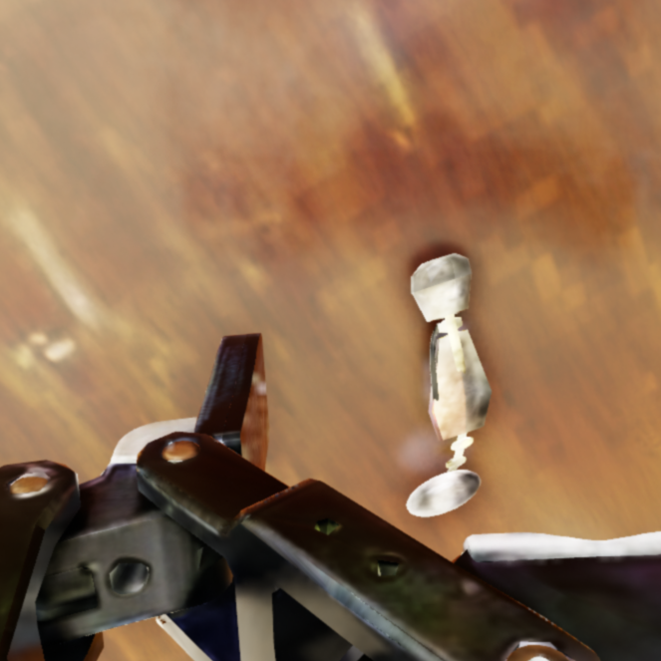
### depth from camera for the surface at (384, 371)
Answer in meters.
0.214

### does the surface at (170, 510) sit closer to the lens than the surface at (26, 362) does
yes

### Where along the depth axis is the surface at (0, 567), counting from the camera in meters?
0.096

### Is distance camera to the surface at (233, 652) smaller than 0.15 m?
yes

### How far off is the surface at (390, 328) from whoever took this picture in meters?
0.209

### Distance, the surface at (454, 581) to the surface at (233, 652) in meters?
0.041

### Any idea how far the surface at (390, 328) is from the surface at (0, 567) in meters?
0.126

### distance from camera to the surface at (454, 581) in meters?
0.086

